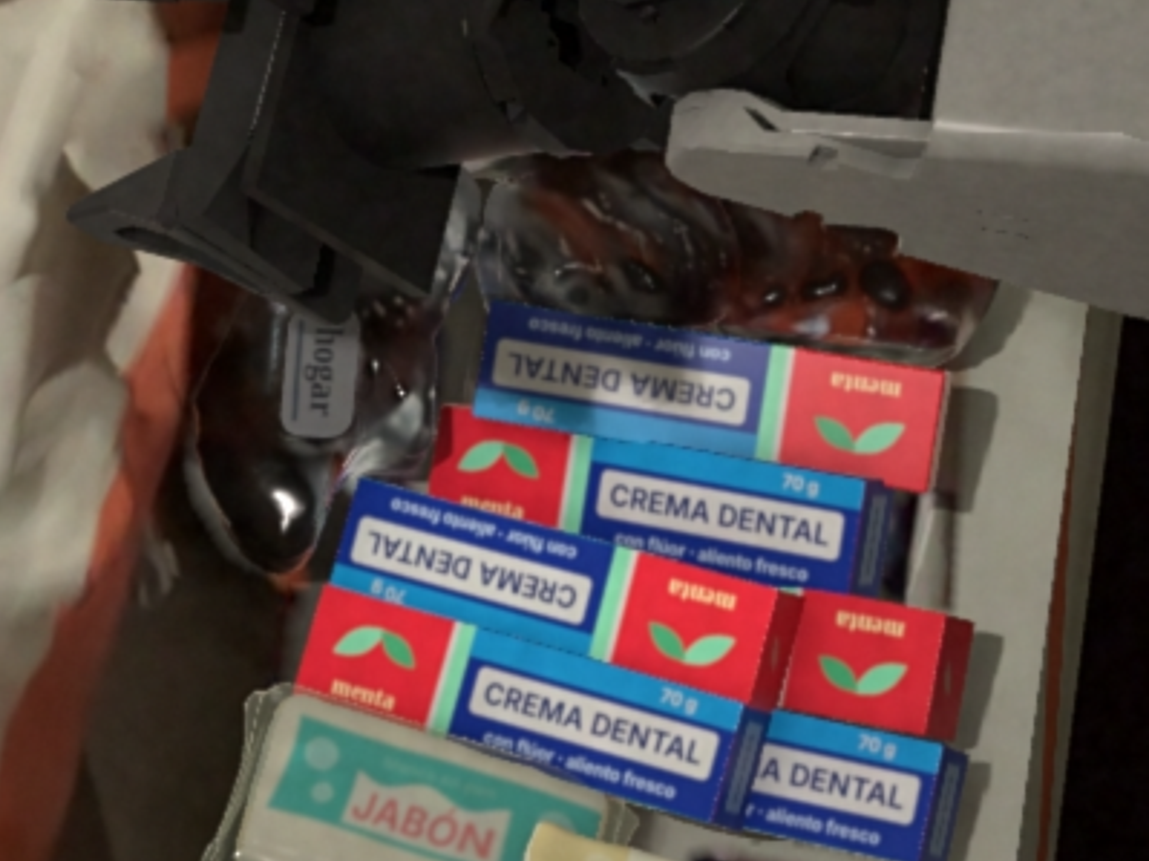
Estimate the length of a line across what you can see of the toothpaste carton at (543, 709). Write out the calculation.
True span: about 14.5 cm
Opposite edges: (308, 640), (756, 772)
Apparent span = sqrt((756 - 308)^2 + (772 - 640)^2) = 467 px
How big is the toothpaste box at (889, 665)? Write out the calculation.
True span: about 5.3 cm
Opposite edges: (791, 647), (964, 680)
Apparent span = sqrt((964 - 791)^2 + (680 - 647)^2) = 176 px
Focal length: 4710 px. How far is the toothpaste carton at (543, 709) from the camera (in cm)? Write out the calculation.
Distance from the camera = focal length * true span / apparent span = 4710 * 14.5 / 467 = 146.2 cm
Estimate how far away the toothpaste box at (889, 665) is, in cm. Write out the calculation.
Distance from the camera = focal length * true span / apparent span = 4710 * 5.3 / 176 = 141.8 cm
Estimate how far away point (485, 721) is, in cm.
142.5
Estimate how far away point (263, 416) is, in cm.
144.7
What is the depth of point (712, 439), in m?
1.445
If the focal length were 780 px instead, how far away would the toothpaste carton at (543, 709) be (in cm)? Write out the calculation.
Distance from the camera = focal length * true span / apparent span = 780 * 14.5 / 467 = 24.2 cm
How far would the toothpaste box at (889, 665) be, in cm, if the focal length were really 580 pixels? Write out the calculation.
Distance from the camera = focal length * true span / apparent span = 580 * 5.3 / 176 = 17.5 cm
